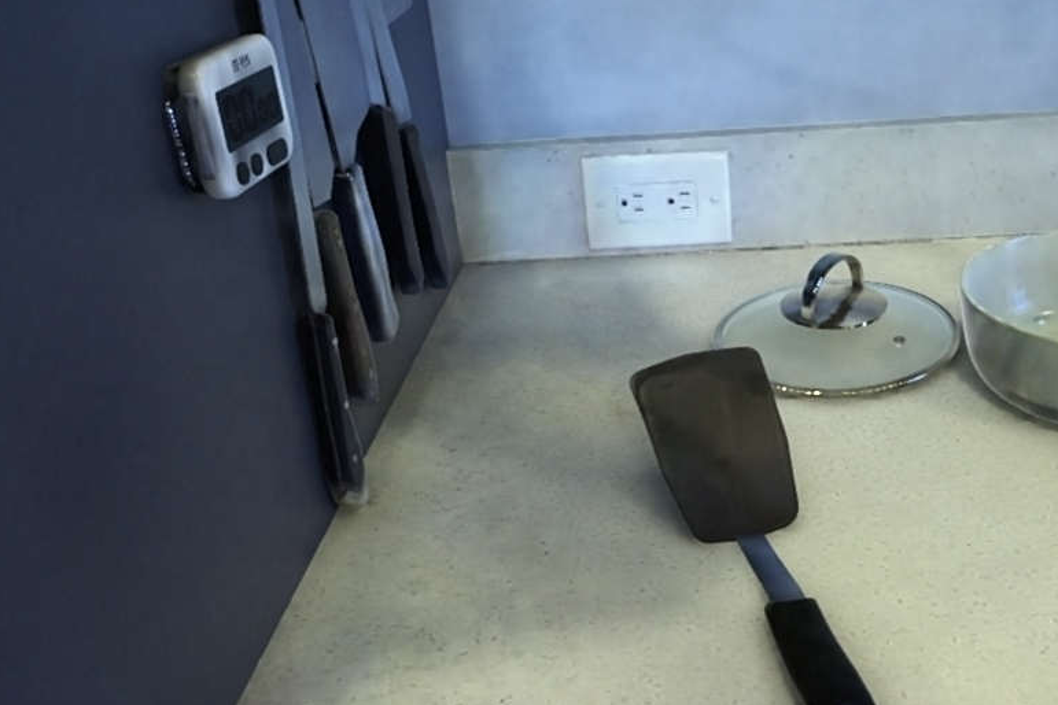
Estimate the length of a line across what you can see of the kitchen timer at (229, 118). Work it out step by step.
Real span ~ 6.3 cm
Edge pixels: (210, 49), (249, 186)
Apparent span = sqrt((249 - 210)**2 + (186 - 49)**2) = 142 px
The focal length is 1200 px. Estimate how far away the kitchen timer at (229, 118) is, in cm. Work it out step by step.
Distance from the camera = focal length * real span / apparent span = 1200 * 6.3 / 142 = 53.2 cm
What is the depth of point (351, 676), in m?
0.580
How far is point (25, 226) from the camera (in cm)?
41.8
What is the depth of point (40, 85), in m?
0.430
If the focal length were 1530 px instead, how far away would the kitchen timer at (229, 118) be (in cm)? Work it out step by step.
Distance from the camera = focal length * real span / apparent span = 1530 * 6.3 / 142 = 67.9 cm
